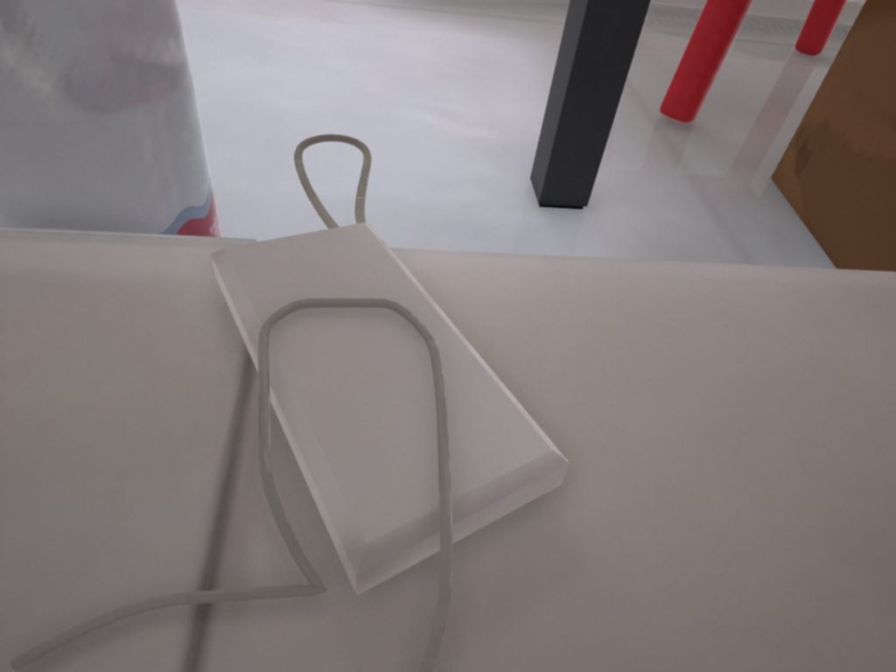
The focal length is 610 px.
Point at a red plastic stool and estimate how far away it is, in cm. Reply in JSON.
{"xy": [696, 74], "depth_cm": 66.5}
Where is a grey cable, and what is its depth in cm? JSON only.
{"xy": [314, 587], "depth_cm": 15.0}
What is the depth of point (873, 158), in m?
0.491
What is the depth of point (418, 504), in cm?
14.8
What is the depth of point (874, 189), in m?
0.487
